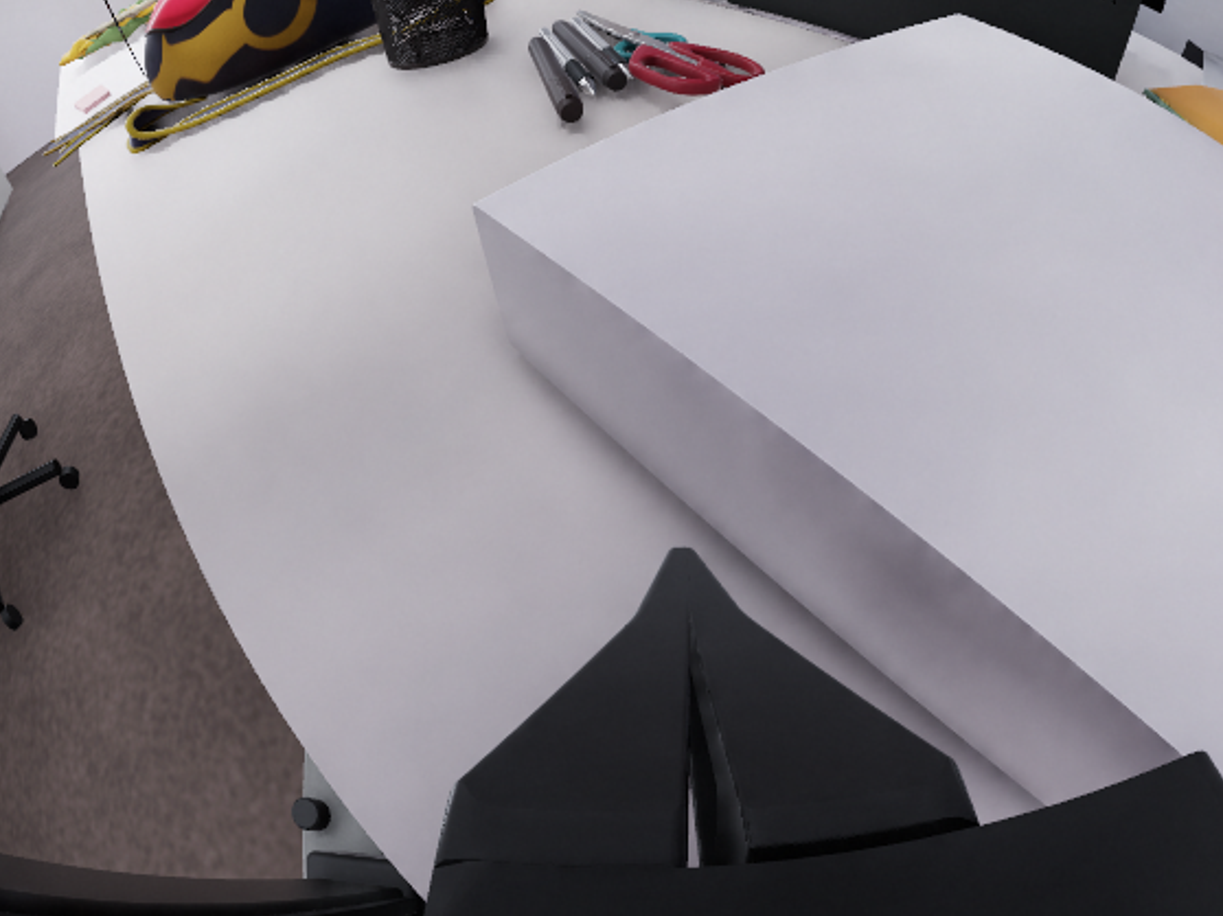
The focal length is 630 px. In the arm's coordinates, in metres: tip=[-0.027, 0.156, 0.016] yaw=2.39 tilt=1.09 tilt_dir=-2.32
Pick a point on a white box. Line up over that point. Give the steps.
White box: pixel (908, 307)
Where the gripper would land: (680, 641)
Gap right in the picture: about 0.056 m
Gap up in the picture: about 0.056 m
Picture right, in the arm's axes = (cos(yaw), sin(yaw)) = (cos(2.39), sin(2.39)) = (-0.731, 0.683)
Picture up, in the arm's axes = (-sin(yaw), cos(yaw)) = (-0.683, -0.731)
Move = gap right * picture right + gap up * picture up = 0.056 * (-0.731, 0.683) + 0.056 * (-0.683, -0.731) = (-0.079, -0.003) m
New position = tip + move = (-0.027, 0.156) + (-0.079, -0.003) = (-0.106, 0.153) m
Length of the move = sqrt((-0.079)^2 + (-0.003)^2) = 0.079 m
Lined up to begin with (within 0.02 m)? 0.079 >= 0.02, so no
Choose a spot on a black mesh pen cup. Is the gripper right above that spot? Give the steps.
Black mesh pen cup: pixel (439, 42)
Where the gripper would land: (680, 641)
Gap right in the picture: about -0.157 m
Gap up in the picture: about 0.399 m
Picture right, in the arm's axes = (cos(yaw), sin(yaw)) = (cos(2.39), sin(2.39)) = (-0.731, 0.683)
Picture up, in the arm's axes = (-sin(yaw), cos(yaw)) = (-0.683, -0.731)
Move = gap right * picture right + gap up * picture up = -0.157 * (-0.731, 0.683) + 0.399 * (-0.683, -0.731) = (-0.158, -0.399) m
New position = tip + move = (-0.027, 0.156) + (-0.158, -0.399) = (-0.185, -0.243) m
Length of the move = sqrt((-0.158)^2 + (-0.399)^2) = 0.429 m
Lined up (within 0.02 m)? 0.429 >= 0.02, so no
